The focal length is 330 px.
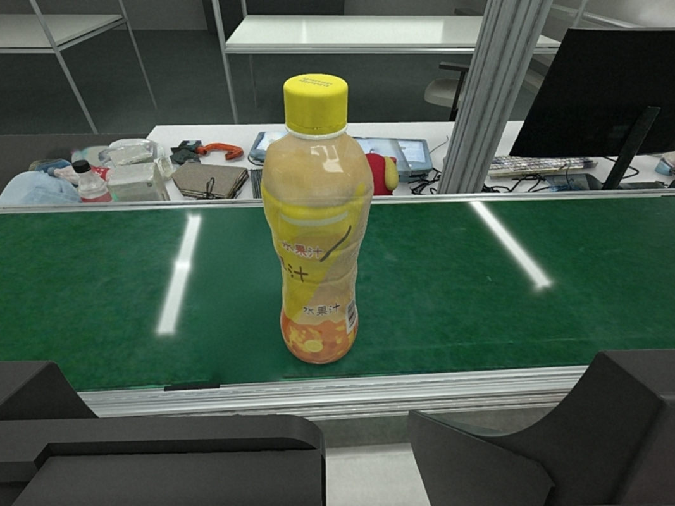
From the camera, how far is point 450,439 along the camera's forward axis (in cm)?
10.4

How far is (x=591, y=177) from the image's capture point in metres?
1.11

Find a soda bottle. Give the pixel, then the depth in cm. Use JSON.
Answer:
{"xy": [100, 191], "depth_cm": 71.0}

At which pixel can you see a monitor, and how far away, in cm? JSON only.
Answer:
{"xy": [663, 104], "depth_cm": 86.7}

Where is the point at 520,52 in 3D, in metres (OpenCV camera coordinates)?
(0.240, -0.263, 0.443)

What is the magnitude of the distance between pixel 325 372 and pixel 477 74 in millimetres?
455

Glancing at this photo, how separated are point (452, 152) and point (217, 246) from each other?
0.42 metres

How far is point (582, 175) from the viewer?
1.11 m

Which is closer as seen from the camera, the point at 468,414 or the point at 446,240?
the point at 446,240

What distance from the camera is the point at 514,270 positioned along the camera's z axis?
38.4 centimetres

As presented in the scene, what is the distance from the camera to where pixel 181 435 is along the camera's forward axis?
36 millimetres

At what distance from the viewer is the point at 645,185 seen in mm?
1049

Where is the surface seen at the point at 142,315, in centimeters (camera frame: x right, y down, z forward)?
(-19.2, 6.2, 32.3)

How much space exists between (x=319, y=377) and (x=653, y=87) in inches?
42.62

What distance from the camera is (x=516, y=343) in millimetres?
314

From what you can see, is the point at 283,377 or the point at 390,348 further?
the point at 390,348

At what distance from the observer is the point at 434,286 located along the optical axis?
0.36 m

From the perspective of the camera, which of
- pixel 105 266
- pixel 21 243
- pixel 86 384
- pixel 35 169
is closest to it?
pixel 86 384

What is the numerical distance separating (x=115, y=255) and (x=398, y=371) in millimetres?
340
